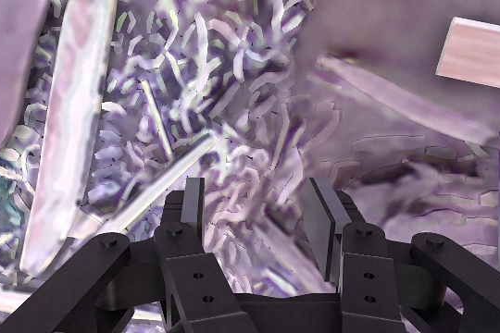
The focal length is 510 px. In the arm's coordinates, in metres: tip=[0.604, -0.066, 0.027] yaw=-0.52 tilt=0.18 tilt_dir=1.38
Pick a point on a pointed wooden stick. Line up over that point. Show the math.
Pointed wooden stick: at (476, 58)
Where the gripper would land: (249, 148)
Offset right in the picture ≈ 0.095 m
Offset up in the picture ≈ 0.052 m
Picture right, in the arm's axes = (cos(yaw), sin(yaw)) = (cos(-0.52), sin(-0.52)) = (0.868, -0.497)
Picture up, in the arm's axes = (-sin(yaw), cos(yaw)) = (0.497, 0.868)
Move = offset right × picture right + offset up × picture up = 0.095 × (0.868, -0.497) + 0.052 × (0.497, 0.868) = (0.108, -0.002) m
New position = tip + move = (0.604, -0.066) + (0.108, -0.002) = (0.712, -0.068) m
Length of the move = √(0.108² + (-0.002)²) = 0.108 m
Already lined up (within 0.02 m)? 0.108 ≥ 0.02, so no
